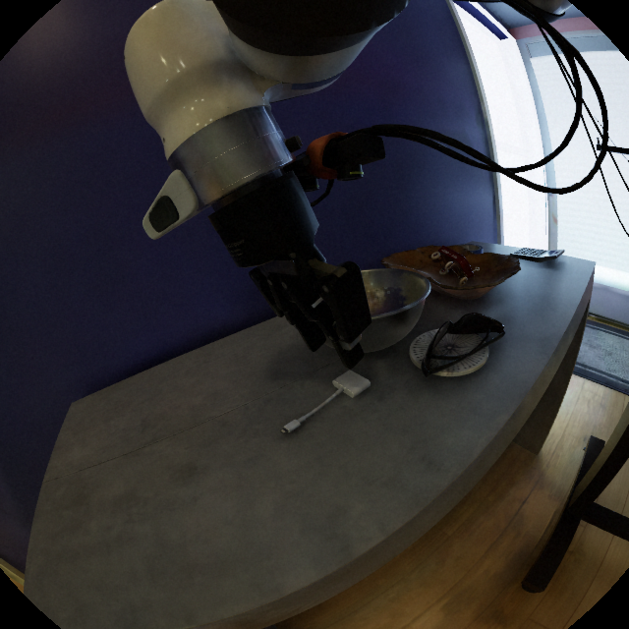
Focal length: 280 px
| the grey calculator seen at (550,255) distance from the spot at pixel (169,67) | 31.0 in |
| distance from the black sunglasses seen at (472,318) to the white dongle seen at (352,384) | 6.9 in |
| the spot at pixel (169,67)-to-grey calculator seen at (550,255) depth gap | 15.7 in |
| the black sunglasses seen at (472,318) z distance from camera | 12.4 in |
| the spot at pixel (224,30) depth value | 4.5 in |
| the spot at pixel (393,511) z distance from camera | 6.4 in |
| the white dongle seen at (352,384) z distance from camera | 11.9 in |
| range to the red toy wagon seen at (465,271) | 18.6 in |
